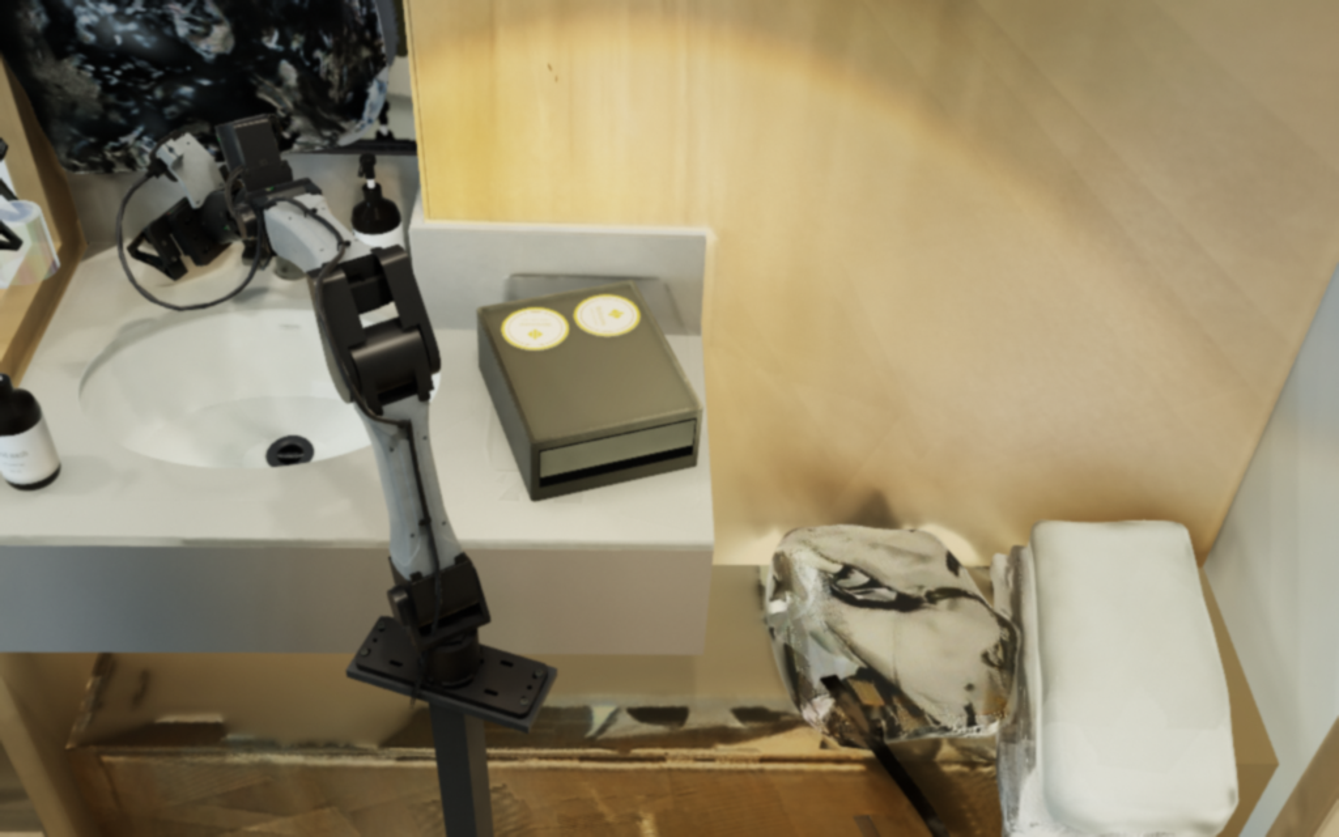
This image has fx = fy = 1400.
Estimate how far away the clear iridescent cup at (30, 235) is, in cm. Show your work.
True size ~ 9.9 cm
Opposite edges: (30, 201), (30, 283)
Size in the image = 283 - 201 = 82 px
Depth = focal length * true size / size in the image = 1400 * 9.9 / 82 = 169.0 cm
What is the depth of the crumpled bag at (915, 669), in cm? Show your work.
True size ~ 38.9 cm
Opposite edges: (778, 543), (990, 737)
Size in the image = sqrt((990 - 778)**2 + (737 - 543)**2) = 287 px
Depth = focal length * true size / size in the image = 1400 * 38.9 / 287 = 189.8 cm
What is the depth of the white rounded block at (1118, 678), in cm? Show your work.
True size ~ 26.4 cm
Opposite edges: (1016, 681), (1225, 675)
Size in the image = sqrt((1225 - 1016)**2 + (681 - 675)**2) = 209 px
Depth = focal length * true size / size in the image = 1400 * 26.4 / 209 = 176.8 cm
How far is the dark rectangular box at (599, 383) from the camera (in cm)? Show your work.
True size ~ 22.5 cm
Opposite edges: (494, 407), (680, 366)
Size in the image = sqrt((680 - 494)**2 + (407 - 366)**2) = 190 px
Depth = focal length * true size / size in the image = 1400 * 22.5 / 190 = 165.8 cm
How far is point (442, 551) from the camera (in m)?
1.387
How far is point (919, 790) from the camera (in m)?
1.895
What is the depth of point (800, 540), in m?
1.992
